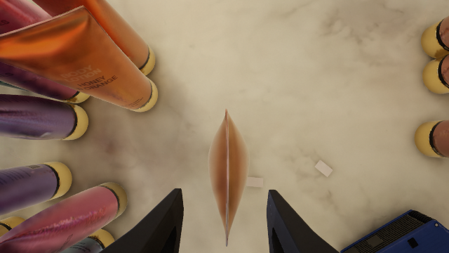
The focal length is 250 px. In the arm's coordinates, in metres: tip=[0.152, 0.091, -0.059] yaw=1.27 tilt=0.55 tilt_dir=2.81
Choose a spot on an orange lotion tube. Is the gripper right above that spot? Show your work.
Orange lotion tube: at (229, 164)
Going straight down, the gripper lands at: (225, 184)
Error right in the picture ≈ 0.003 m
Error up in the picture ≈ 0.011 m
Picture right, in the arm's axes = (cos(yaw), sin(yaw)) = (cos(1.27), sin(1.27)) = (0.296, 0.955)
Picture up, in the arm's axes = (-sin(yaw), cos(yaw)) = (-0.955, 0.296)
Move = error right * picture right + error up * picture up = 0.003 * (0.296, 0.955) + 0.011 * (-0.955, 0.296) = (-0.010, 0.006) m
New position = tip + move = (0.152, 0.091) + (-0.010, 0.006) = (0.142, 0.097) m
Distance to move = sqrt((-0.010)^2 + 0.006^2) = 0.012 m
Lined up (within 0.02 m)? 0.012 < 0.02, so yes
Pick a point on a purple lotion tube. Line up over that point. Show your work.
Purple lotion tube: at (34, 178)
Going straight down, the gripper lands at: (225, 184)
Error right in the picture ≈ -0.206 m
Error up in the picture ≈ -0.019 m (measured in the arm's xy plane; from this camera angle, the point appears above the landing spot)
Picture right, in the arm's axes = (cos(yaw), sin(yaw)) = (cos(1.27), sin(1.27)) = (0.296, 0.955)
Picture up, in the arm's axes = (-sin(yaw), cos(yaw)) = (-0.955, 0.296)
Move = error right * picture right + error up * picture up = -0.206 * (0.296, 0.955) + (-0.019) * (-0.955, 0.296) = (-0.043, -0.202) m
New position = tip + move = (0.152, 0.091) + (-0.043, -0.202) = (0.109, -0.111) m
Distance to move = sqrt((-0.043)^2 + (-0.202)^2) = 0.207 m
Lined up to begin with (within 0.02 m)? 0.207 >= 0.02, so no
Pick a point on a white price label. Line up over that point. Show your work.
White price label: at (257, 183)
Going straight down, the gripper lands at: (225, 184)
Error right in the picture ≈ 0.041 m
Error up in the picture ≈ -0.032 m
Picture right, in the arm's axes = (cos(yaw), sin(yaw)) = (cos(1.27), sin(1.27)) = (0.296, 0.955)
Picture up, in the arm's axes = (-sin(yaw), cos(yaw)) = (-0.955, 0.296)
Move = error right * picture right + error up * picture up = 0.041 * (0.296, 0.955) + (-0.032) * (-0.955, 0.296) = (0.043, 0.030) m
New position = tip + move = (0.152, 0.091) + (0.043, 0.030) = (0.195, 0.121) m
Distance to move = sqrt(0.043^2 + 0.030^2) = 0.052 m
Lined up to begin with (within 0.02 m)? 0.052 >= 0.02, so no
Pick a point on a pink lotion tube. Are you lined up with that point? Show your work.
Pink lotion tube: at (72, 216)
Going straight down, the gripper lands at: (225, 184)
Error right in the picture ≈ -0.127 m
Error up in the picture ≈ -0.039 m
Picture right, in the arm's axes = (cos(yaw), sin(yaw)) = (cos(1.27), sin(1.27)) = (0.296, 0.955)
Picture up, in the arm's axes = (-sin(yaw), cos(yaw)) = (-0.955, 0.296)
Move = error right * picture right + error up * picture up = -0.127 * (0.296, 0.955) + (-0.039) * (-0.955, 0.296) = (0.000, -0.133) m
New position = tip + move = (0.152, 0.091) + (0.000, -0.133) = (0.152, -0.042) m
Distance to move = sqrt(0.000^2 + (-0.133)^2) = 0.133 m
Lined up (within 0.02 m)? 0.133 >= 0.02, so no
